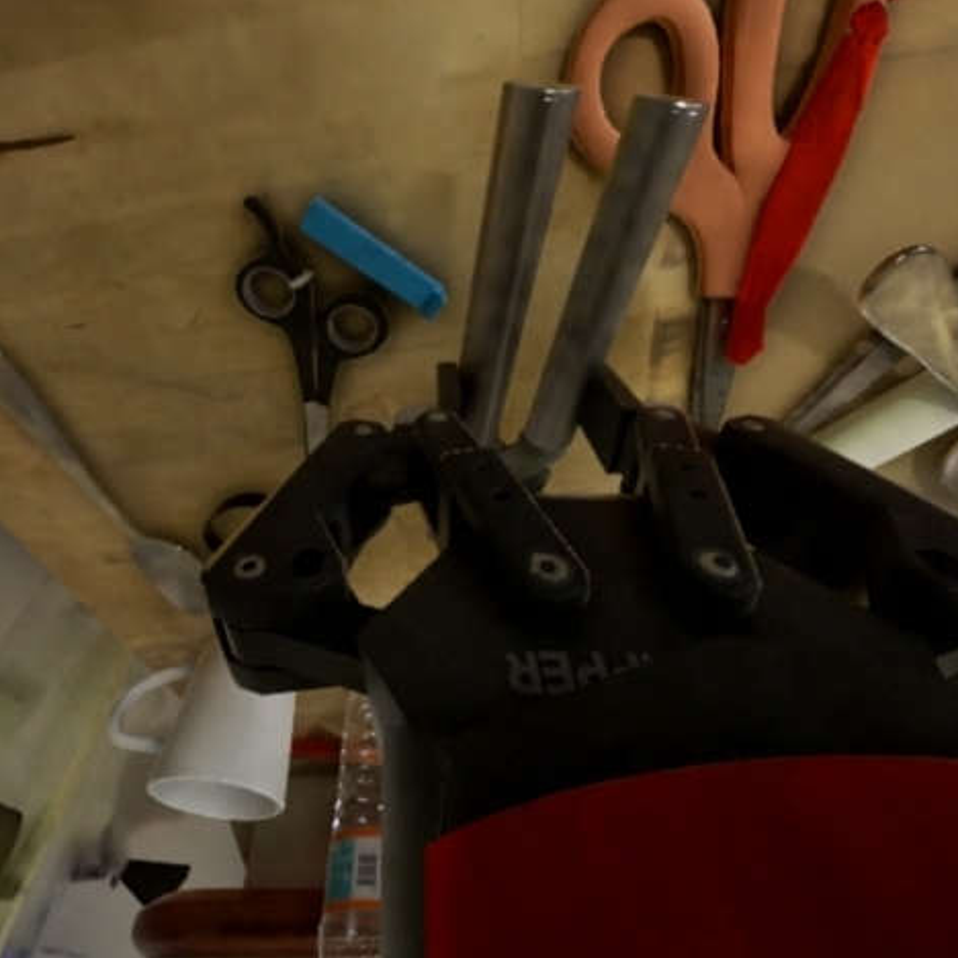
Before grasping, in my camera's picture, do I need to go up or down to point straight at the small blue bag clip near (387,260)? Answer in a sentence. -> That's a move up.
Before grasping, in my camera's picture, do I need to go up or down to point straight at point (271,707)? Answer in a sentence. -> That's a move down.
Find the distance between the small blue bag clip near (387,260) and the camera. Tell me briefly. -> Approximately 7.2 inches.
How far forward must the end effector still travel before its fingertips draw level with the black scissors near (312,377)? Tell me briefly. -> 1.7 inches ahead.
